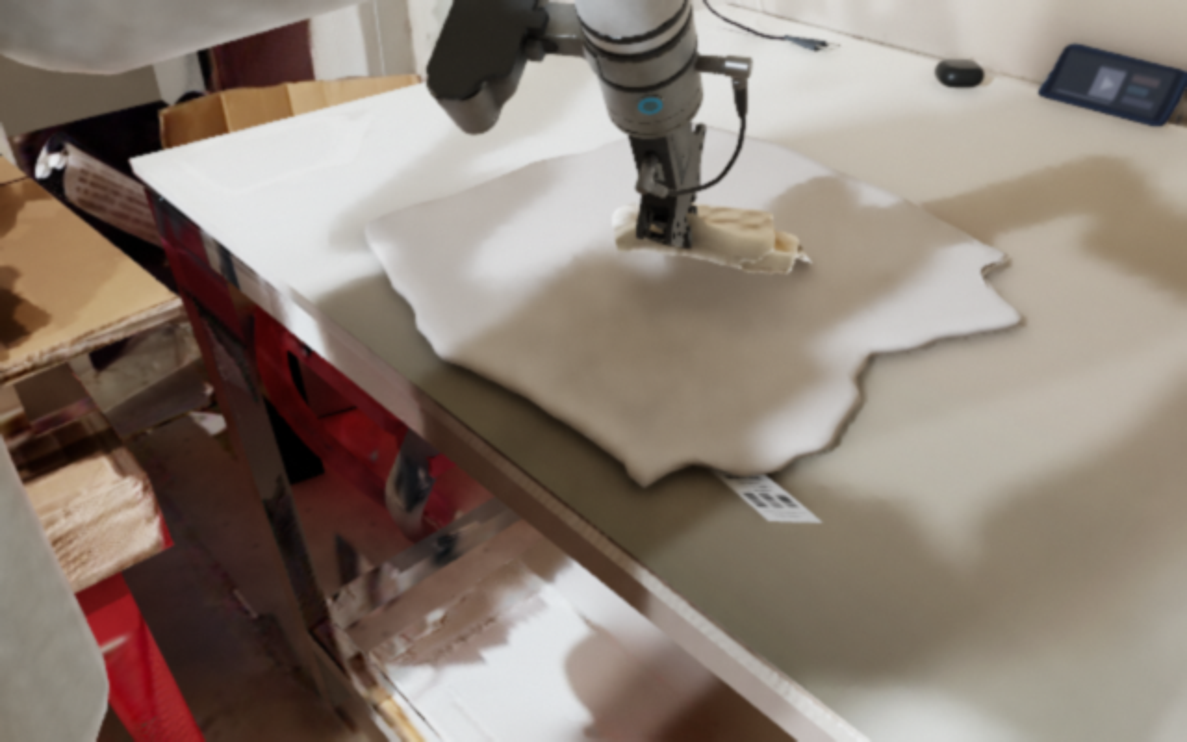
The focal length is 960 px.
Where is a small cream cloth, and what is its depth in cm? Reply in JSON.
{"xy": [711, 234], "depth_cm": 67.0}
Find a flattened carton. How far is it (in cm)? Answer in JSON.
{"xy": [32, 366], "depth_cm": 71.2}
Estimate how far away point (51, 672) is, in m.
0.319
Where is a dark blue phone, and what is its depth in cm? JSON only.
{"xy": [1100, 88], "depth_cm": 110.1}
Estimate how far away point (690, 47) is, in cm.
49.2
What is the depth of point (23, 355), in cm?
70.5
